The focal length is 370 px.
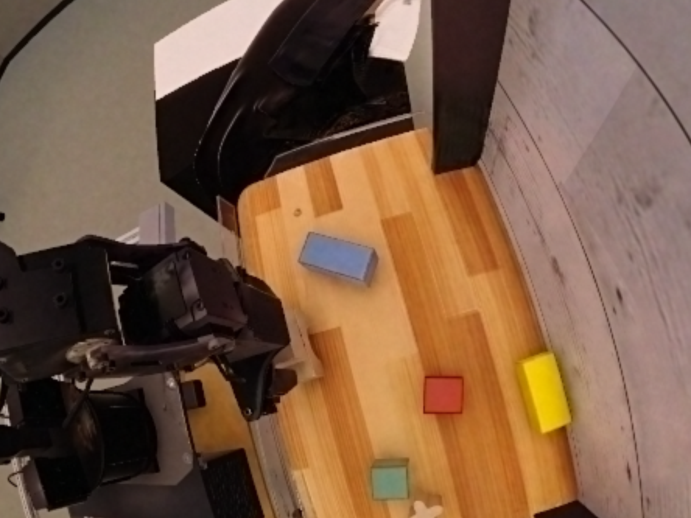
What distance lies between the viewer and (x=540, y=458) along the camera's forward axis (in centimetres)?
24.2

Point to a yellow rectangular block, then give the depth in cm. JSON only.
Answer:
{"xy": [547, 383], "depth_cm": 23.6}

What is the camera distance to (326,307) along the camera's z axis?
322 millimetres

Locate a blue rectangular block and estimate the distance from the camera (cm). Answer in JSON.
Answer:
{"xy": [333, 252], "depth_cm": 30.4}

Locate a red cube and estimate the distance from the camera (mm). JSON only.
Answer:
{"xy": [445, 399], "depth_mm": 250}

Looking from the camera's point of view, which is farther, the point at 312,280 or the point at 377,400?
the point at 312,280

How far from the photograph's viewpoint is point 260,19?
555mm

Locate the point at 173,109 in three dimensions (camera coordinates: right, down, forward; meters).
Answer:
(-0.288, -0.256, 0.535)

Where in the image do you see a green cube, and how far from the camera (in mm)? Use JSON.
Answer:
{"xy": [397, 470], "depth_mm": 242}

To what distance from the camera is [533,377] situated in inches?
9.46

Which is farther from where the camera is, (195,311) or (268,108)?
(268,108)

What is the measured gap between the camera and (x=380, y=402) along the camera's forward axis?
0.944 feet

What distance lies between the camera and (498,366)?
0.274 m

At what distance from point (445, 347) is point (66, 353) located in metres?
0.268

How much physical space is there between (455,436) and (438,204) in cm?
20.6

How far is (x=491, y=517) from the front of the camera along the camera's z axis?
0.236 m

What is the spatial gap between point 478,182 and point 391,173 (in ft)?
0.275

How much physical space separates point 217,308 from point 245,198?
264 mm

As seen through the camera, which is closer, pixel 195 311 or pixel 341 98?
pixel 195 311

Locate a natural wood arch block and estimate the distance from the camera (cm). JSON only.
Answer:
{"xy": [310, 366], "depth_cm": 28.1}

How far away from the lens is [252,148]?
0.471m

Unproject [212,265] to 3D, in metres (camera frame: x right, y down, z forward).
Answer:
(-0.057, 0.002, 0.149)
